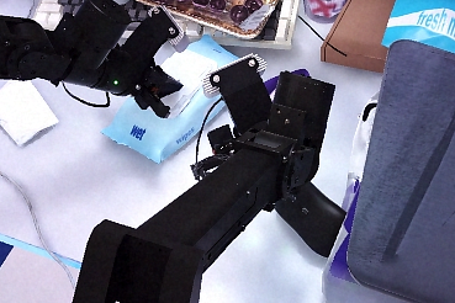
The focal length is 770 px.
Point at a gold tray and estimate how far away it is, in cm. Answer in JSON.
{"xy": [228, 12], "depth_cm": 124.2}
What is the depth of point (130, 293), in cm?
54.3
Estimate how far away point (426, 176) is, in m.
0.945
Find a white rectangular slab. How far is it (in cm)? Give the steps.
Pixel: (16, 106)
Edge pixels: (1, 124), (41, 96)
Size in the image = sqrt((41 - 1)**2 + (124 - 96)**2) = 49 px
True size ~ 7.3 cm
Distance from the camera = focal length * true size / size in the image = 770 * 7.3 / 49 = 114.7 cm
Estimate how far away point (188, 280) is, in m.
0.508
